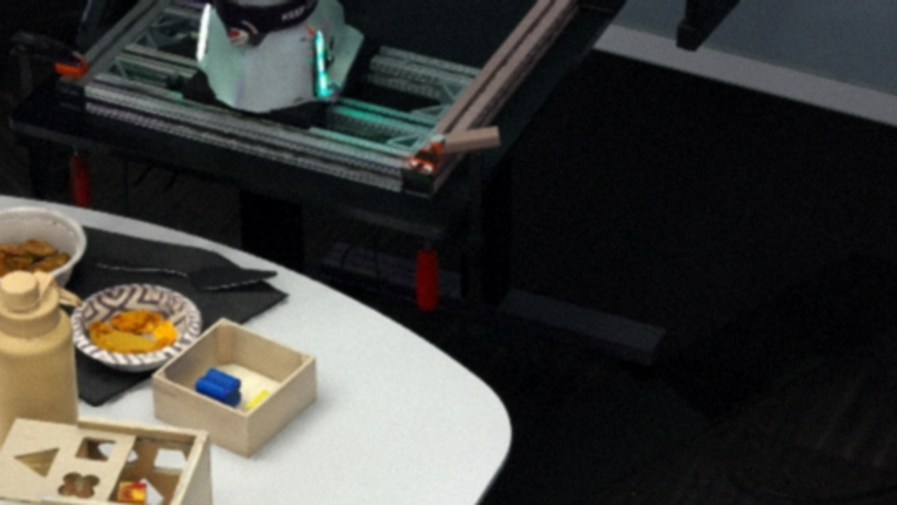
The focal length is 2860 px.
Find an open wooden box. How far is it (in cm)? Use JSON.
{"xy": [279, 359], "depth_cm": 323.1}
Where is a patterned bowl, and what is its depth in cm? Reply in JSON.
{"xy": [166, 304], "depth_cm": 333.3}
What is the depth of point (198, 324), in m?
3.28
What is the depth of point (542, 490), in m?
4.25
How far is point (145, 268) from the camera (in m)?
3.42
